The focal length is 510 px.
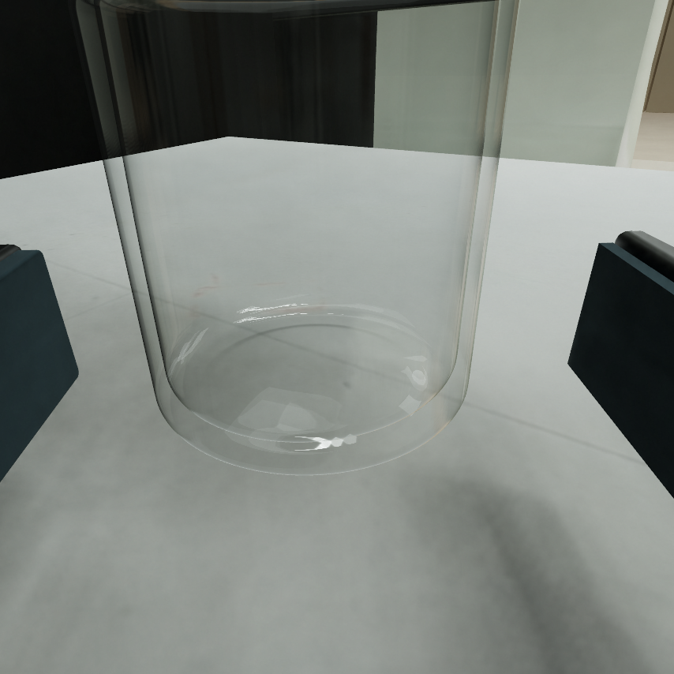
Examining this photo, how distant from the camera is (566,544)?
84 mm

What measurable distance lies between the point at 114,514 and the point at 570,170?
347 mm

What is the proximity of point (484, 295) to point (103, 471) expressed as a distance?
0.410ft

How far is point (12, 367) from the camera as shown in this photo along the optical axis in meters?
0.064

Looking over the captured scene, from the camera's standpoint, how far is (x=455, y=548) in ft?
0.273

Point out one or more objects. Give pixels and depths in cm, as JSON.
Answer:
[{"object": "clear glass jar", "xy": [289, 290], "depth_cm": 7.6}]

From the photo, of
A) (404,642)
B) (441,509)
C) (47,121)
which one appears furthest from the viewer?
(47,121)

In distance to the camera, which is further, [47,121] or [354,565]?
[47,121]

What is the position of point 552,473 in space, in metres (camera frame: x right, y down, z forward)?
(0.041, 0.026, 0.098)

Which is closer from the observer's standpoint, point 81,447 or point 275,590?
point 275,590

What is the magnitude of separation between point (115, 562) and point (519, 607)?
0.063m

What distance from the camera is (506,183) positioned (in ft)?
1.022

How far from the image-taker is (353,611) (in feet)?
0.242

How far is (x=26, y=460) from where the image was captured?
102 mm

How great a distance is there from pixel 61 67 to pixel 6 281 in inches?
45.87

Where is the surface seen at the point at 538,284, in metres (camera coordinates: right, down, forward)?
(0.069, -0.018, 0.177)

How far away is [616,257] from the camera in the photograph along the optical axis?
0.225 ft

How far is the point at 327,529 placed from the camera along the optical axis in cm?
8.7
